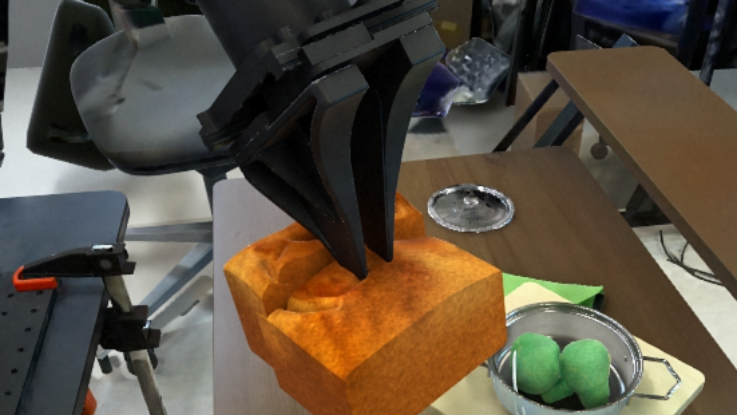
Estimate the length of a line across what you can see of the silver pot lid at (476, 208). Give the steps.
Real span ≈ 9.9 cm
Edges: (427, 208), (514, 208)
Apparent span = 514 - 427 = 87 px
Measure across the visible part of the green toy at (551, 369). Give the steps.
Real span ≈ 6.1 cm
Edges: (509, 365), (608, 375)
Apparent span = sqrt((608 - 509)^2 + (375 - 365)^2) = 100 px
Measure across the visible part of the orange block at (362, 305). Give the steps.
Real span ≈ 11.2 cm
Edges: (275, 375), (444, 241)
Apparent span = sqrt((444 - 275)^2 + (375 - 241)^2) = 216 px
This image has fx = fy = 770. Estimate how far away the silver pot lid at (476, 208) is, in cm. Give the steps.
Distance = focal length * real span / apparent span = 770 * 9.9 / 87 = 87.6 cm
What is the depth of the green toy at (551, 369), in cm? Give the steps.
Distance = focal length * real span / apparent span = 770 * 6.1 / 100 = 47.0 cm
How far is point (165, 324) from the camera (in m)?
1.775
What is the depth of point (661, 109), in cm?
79.5
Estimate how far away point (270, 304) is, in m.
0.369
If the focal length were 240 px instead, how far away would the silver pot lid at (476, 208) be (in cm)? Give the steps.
Distance = focal length * real span / apparent span = 240 * 9.9 / 87 = 27.3 cm
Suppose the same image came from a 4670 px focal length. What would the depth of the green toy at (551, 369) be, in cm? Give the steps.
Distance = focal length * real span / apparent span = 4670 * 6.1 / 100 = 284.9 cm
